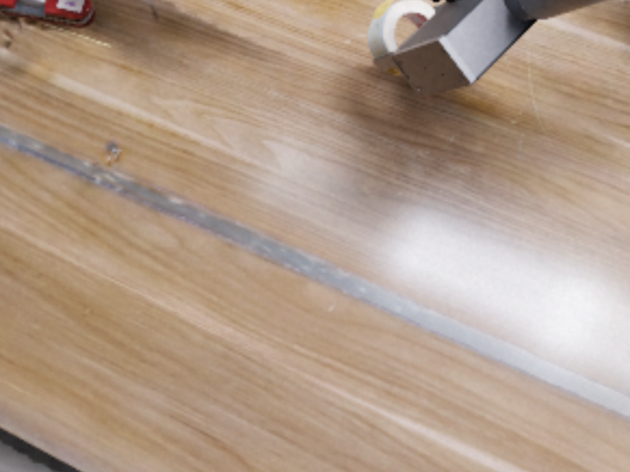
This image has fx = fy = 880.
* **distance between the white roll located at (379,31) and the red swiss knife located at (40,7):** 39.3 centimetres
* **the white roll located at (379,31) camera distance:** 79.9 centimetres
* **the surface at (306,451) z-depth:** 82.6 centimetres
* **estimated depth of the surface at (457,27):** 63.8 centimetres
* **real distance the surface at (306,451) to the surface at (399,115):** 35.0 centimetres
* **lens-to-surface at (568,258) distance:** 86.8 centimetres
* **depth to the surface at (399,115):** 91.6 centimetres
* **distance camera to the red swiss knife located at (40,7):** 93.8 centimetres
